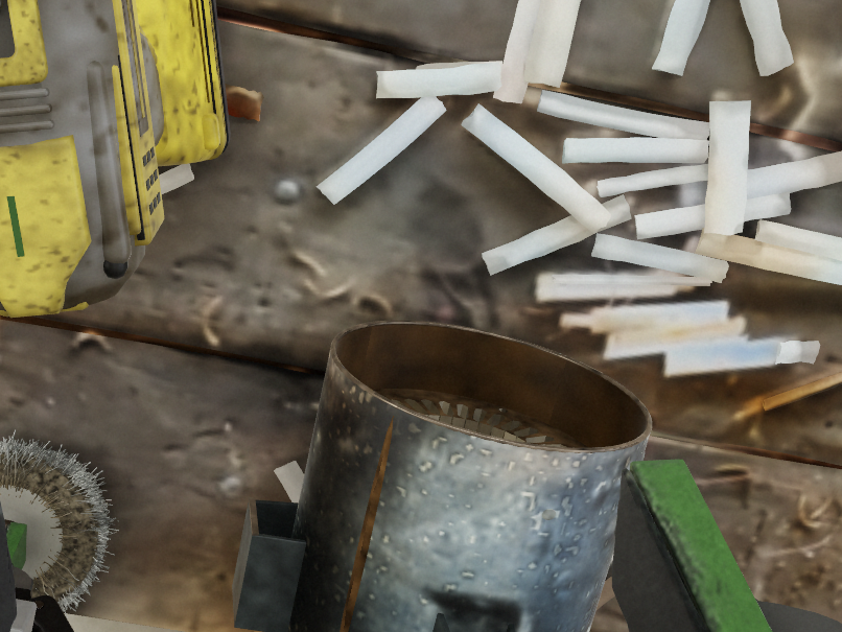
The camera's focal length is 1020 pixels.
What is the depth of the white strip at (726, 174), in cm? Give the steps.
Physical span ≈ 6.0 cm
Endpoints: (724, 234), (730, 101)
Apparent span = √((730 - 724)² + (234 - 101)²) = 133 px
Distance = focal length × physical span / apparent span = 1020 × 6.0 / 133 = 46.0 cm
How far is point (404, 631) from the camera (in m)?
0.381
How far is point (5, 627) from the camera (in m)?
0.145
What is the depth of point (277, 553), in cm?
41.4
